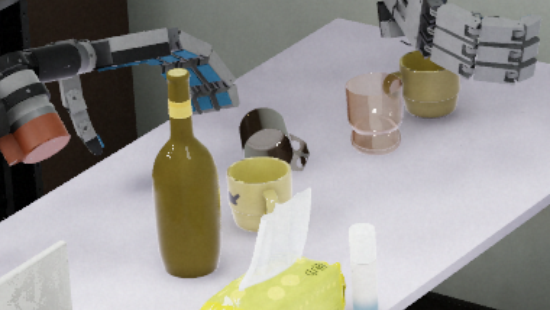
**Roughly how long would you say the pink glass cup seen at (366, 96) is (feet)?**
0.4 feet

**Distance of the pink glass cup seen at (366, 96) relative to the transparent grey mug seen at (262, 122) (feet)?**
0.5 feet

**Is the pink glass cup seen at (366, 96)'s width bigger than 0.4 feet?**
no

